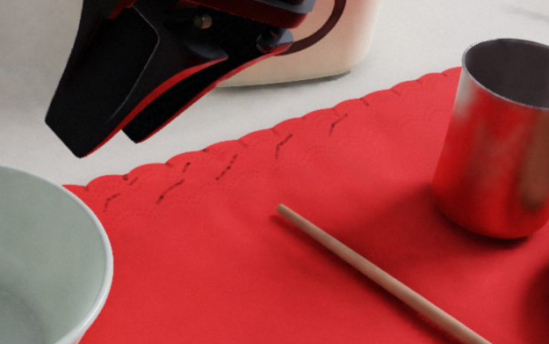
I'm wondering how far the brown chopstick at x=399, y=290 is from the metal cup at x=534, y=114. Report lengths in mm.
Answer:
Approximately 101 mm
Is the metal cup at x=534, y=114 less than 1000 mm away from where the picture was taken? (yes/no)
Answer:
Yes
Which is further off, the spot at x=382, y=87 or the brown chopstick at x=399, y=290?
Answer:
The spot at x=382, y=87
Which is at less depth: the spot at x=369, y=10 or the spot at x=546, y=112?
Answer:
The spot at x=546, y=112
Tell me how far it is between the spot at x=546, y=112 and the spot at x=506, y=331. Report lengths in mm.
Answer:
Approximately 101 mm
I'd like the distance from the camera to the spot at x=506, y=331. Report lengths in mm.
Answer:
Approximately 471 mm
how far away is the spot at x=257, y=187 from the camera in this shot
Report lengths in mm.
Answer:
Approximately 532 mm
